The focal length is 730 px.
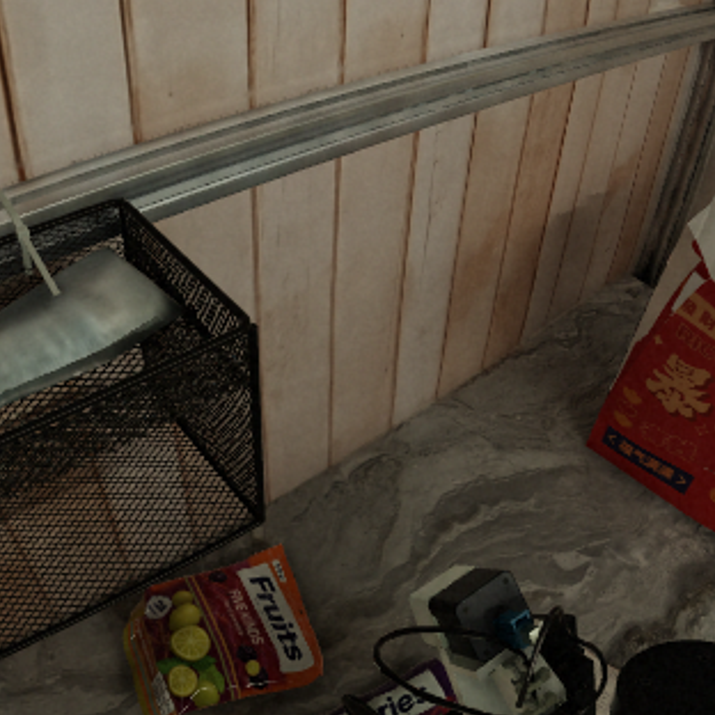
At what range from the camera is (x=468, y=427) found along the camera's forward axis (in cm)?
72.7

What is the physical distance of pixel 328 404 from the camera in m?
0.62

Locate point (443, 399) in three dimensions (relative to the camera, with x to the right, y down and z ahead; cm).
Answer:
(8.9, 4.4, 75.2)

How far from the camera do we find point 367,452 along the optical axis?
0.70 meters

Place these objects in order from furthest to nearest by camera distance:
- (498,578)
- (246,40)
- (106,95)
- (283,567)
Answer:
(283,567), (246,40), (106,95), (498,578)

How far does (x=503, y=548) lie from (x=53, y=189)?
485 mm

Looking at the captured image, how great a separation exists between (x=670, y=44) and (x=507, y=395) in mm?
390

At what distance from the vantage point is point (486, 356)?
782 mm

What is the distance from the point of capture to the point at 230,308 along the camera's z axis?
256 millimetres

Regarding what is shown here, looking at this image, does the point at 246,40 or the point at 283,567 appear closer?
the point at 246,40

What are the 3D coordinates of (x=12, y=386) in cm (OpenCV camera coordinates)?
(-12.7, 1.3, 24.8)

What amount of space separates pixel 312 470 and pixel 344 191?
0.924ft

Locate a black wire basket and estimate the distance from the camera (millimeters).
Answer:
(202, 349), 239 millimeters

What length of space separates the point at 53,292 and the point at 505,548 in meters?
0.48

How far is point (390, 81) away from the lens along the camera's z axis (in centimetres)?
41.3

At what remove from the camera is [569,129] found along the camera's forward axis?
0.65 metres

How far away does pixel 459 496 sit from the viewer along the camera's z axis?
666 mm
